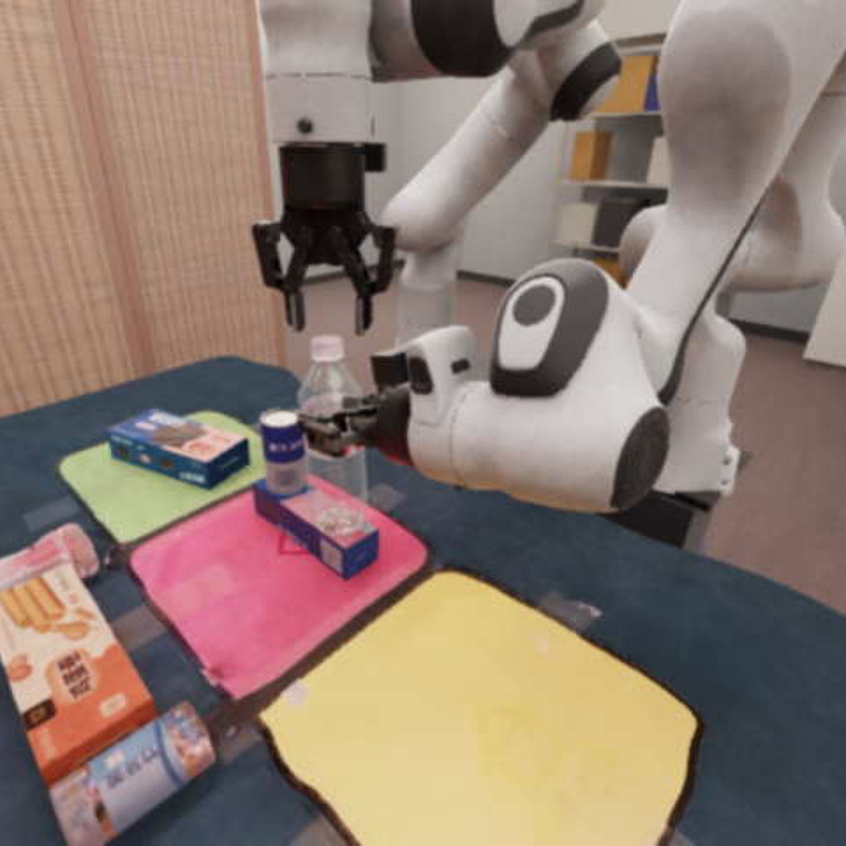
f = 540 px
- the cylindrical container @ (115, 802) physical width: 5.3 cm.
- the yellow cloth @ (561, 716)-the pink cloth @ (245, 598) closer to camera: The yellow cloth.
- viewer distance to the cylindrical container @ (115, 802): 38.2 cm.
